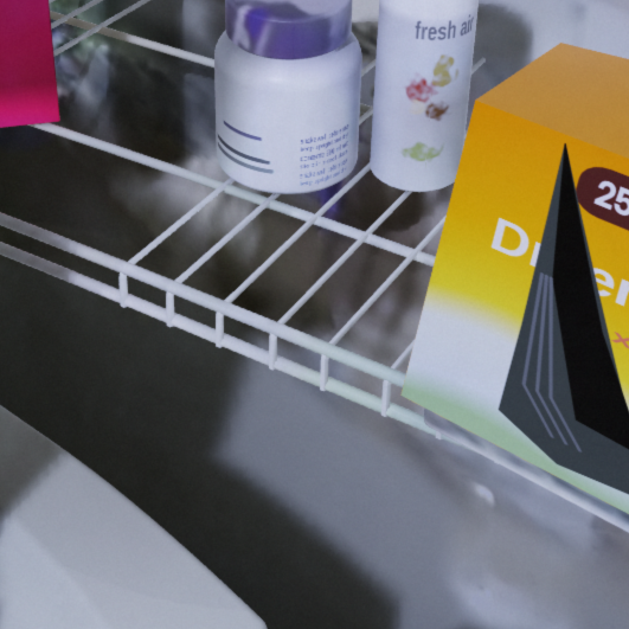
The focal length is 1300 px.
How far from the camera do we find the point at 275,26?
0.608 meters

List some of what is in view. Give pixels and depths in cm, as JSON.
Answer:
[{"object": "white tub", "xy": [316, 116], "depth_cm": 63.5}, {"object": "white can", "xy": [423, 83], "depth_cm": 62.7}]

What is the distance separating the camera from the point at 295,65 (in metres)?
0.621

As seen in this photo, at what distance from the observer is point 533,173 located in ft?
1.418

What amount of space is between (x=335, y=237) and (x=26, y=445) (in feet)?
0.930

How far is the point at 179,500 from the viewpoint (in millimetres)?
1235

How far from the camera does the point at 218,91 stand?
649 millimetres

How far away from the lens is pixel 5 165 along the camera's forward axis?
1.125 meters

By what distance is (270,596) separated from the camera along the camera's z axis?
122.9cm

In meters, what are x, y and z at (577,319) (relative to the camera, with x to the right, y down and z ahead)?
(0.088, 0.001, 0.440)

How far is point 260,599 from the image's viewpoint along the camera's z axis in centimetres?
124.2

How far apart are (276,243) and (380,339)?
106 mm

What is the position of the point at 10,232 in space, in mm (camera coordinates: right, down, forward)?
(-277, -75, 1173)
